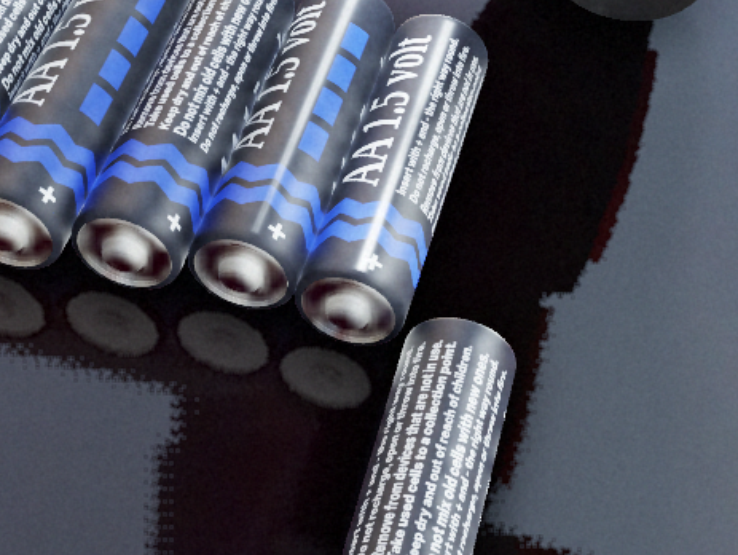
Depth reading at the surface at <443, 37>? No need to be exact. Estimated at 0.23 metres.
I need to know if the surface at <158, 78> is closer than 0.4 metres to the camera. yes
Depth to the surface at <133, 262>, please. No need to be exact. Roughly 0.21 metres.
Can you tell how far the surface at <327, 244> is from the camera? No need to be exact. Depth: 0.21 metres.
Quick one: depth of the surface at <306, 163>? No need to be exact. Estimated at 0.22 metres.
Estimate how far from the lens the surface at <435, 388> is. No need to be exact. 0.20 metres or so.
